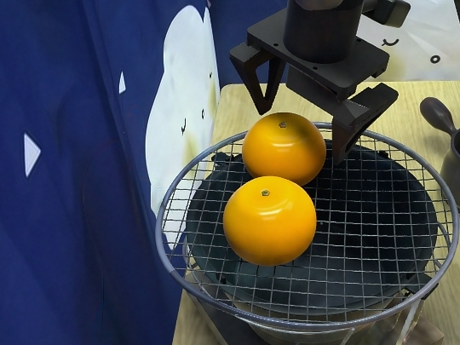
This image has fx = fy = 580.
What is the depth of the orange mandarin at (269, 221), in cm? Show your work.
True size ≈ 7.3 cm
Edge pixels: (223, 221), (316, 221)
Size in the image = 316 - 223 = 93 px
Distance = focal length * true size / size in the image = 580 * 7.3 / 93 = 45.5 cm
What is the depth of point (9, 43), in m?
0.333
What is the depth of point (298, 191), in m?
0.459
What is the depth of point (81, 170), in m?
0.465
